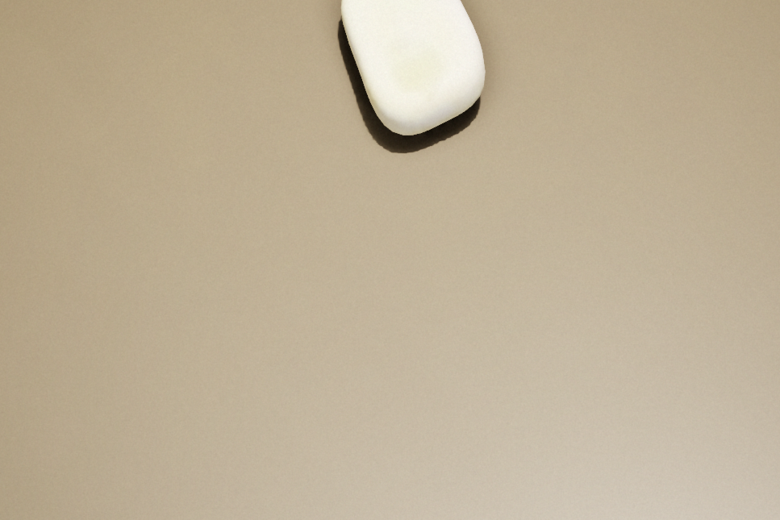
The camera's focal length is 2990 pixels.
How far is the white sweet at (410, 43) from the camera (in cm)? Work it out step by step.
Physical size: about 1.8 cm
Endpoints: (357, 66), (469, 18)
Size in the image = sqrt((469 - 357)^2 + (66 - 18)^2) = 122 px
Depth = focal length * physical size / size in the image = 2990 * 1.8 / 122 = 44.1 cm
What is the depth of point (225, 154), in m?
0.44
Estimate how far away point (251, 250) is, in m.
0.43
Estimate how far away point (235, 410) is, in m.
0.43
